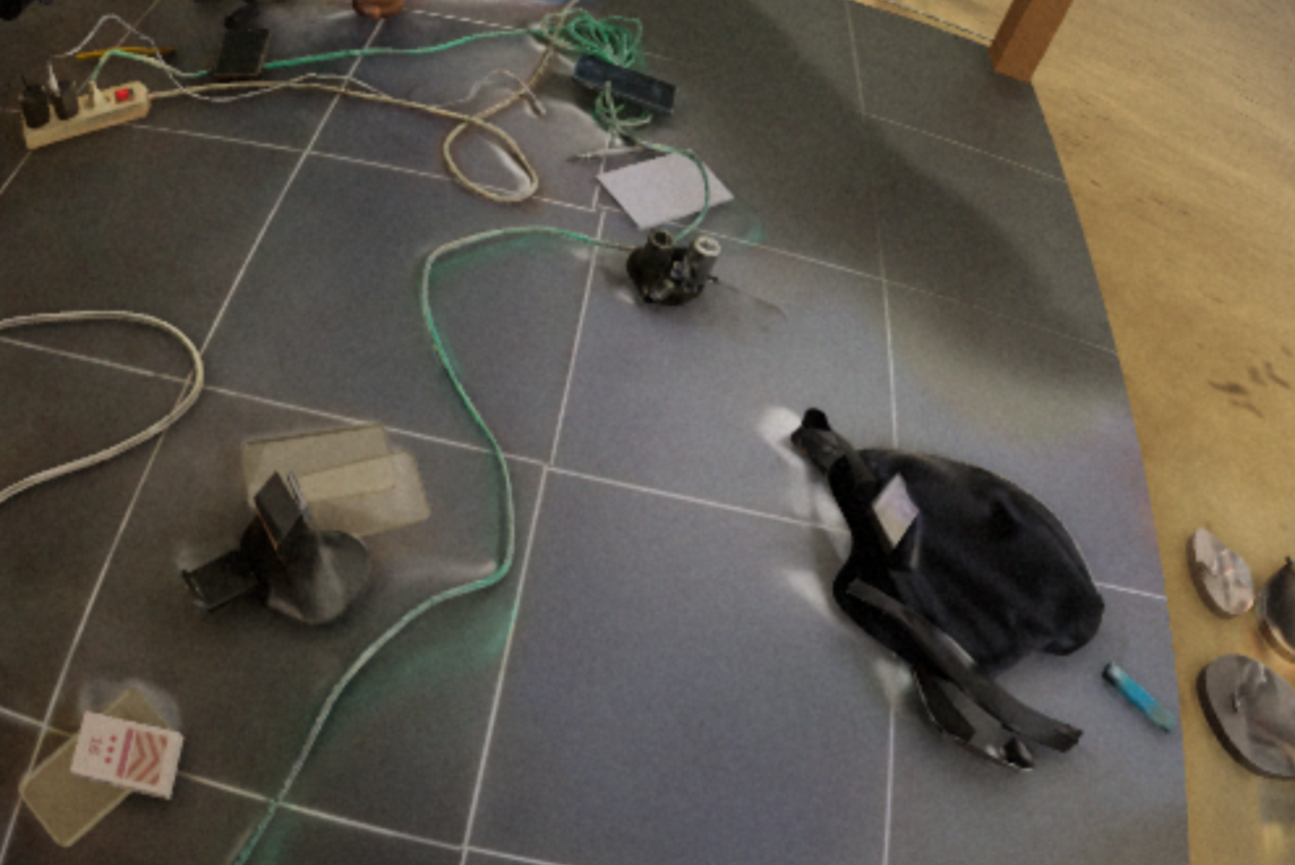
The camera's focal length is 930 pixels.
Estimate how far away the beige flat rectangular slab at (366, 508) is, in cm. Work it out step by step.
Actual size ≈ 8.0 cm
Opposite edges: (355, 460), (373, 535)
Apparent size = √((373 − 355)² + (535 − 460)²) = 77 px
Distance from the camera = focal length × actual size / apparent size = 930 × 8.0 / 77 = 96.6 cm
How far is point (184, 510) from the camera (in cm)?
89.8
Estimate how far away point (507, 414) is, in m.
1.009
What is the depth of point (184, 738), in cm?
77.6
